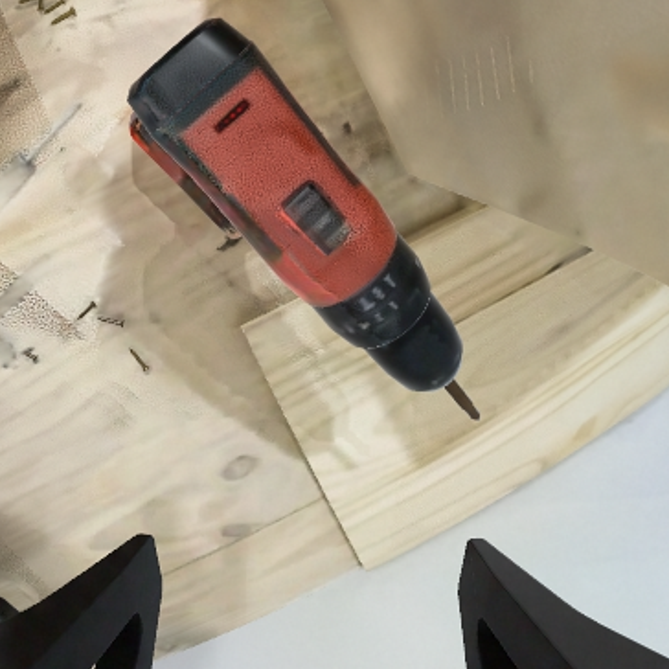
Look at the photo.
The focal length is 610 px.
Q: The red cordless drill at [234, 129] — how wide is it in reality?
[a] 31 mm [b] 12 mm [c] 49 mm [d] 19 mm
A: c
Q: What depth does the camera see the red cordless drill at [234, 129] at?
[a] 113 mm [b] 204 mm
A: b
